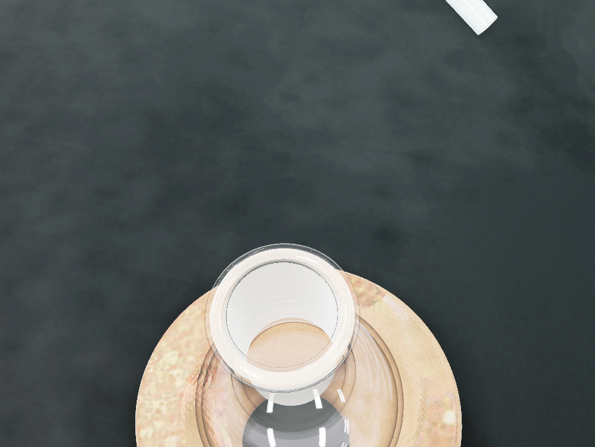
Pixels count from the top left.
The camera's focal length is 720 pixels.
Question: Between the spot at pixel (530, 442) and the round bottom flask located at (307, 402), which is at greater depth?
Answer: the spot at pixel (530, 442)

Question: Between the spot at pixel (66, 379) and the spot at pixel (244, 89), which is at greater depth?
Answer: the spot at pixel (244, 89)

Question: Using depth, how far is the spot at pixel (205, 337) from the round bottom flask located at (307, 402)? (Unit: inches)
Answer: approx. 2.2 in

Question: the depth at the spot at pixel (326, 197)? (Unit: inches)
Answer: approx. 9.8 in

